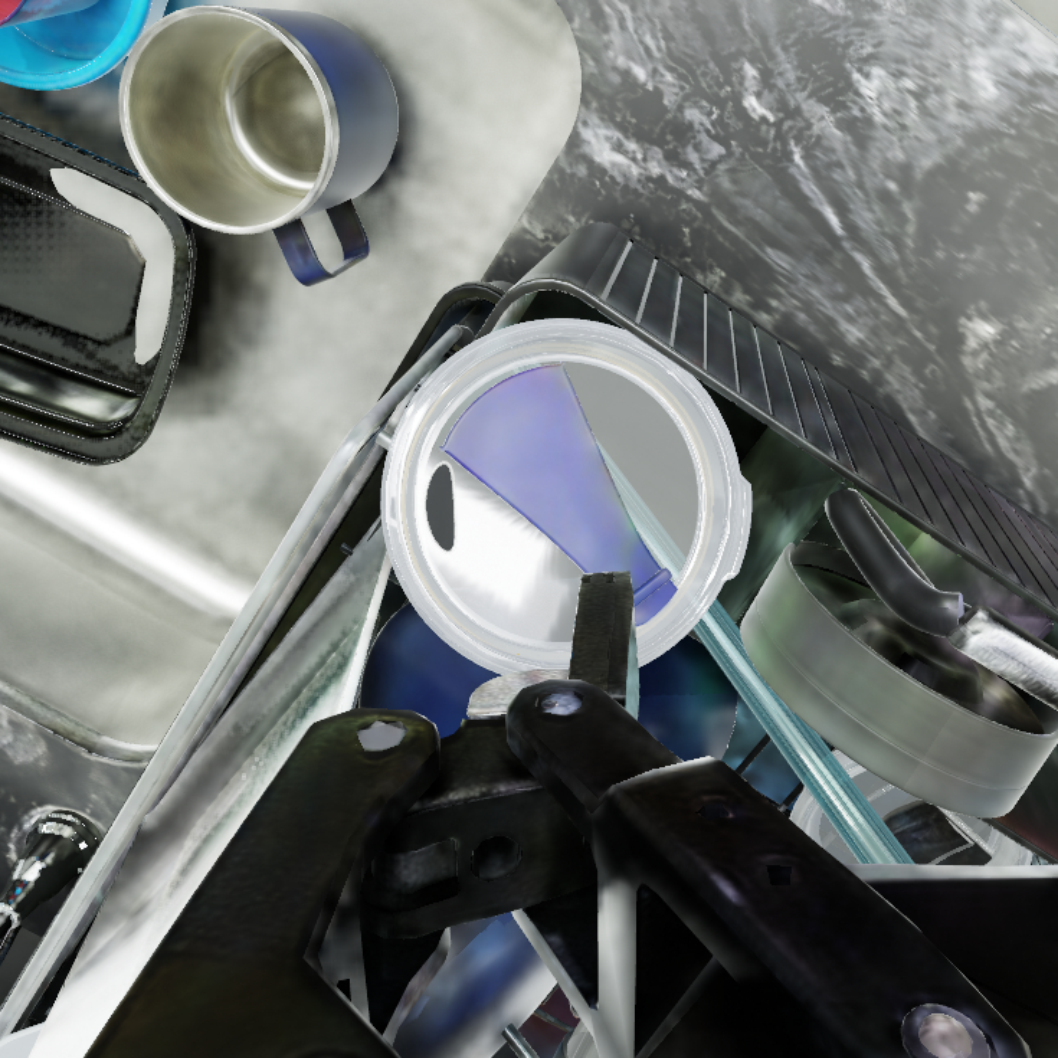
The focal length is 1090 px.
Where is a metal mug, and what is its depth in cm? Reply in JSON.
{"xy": [249, 108], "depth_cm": 52.4}
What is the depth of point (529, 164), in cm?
53.9
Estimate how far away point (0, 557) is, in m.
0.571
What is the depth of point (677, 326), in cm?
28.7
